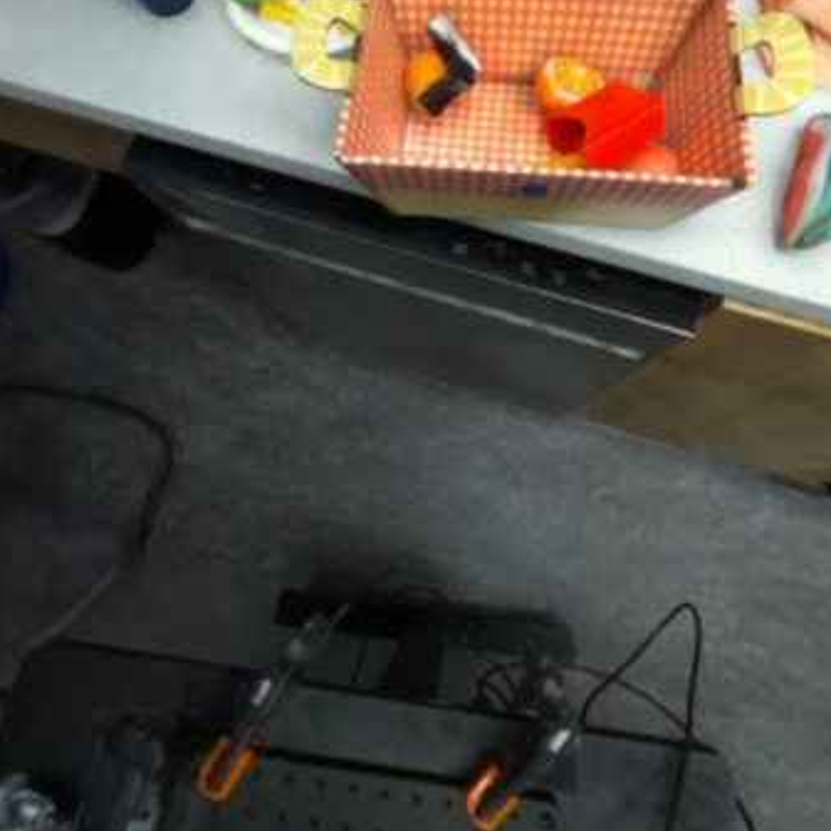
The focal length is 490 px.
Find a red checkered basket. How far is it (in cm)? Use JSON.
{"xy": [528, 3], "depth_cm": 38.1}
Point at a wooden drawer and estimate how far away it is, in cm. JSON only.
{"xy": [829, 369], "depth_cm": 48.5}
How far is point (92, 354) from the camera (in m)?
1.294
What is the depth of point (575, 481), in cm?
120.3
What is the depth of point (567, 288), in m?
0.464
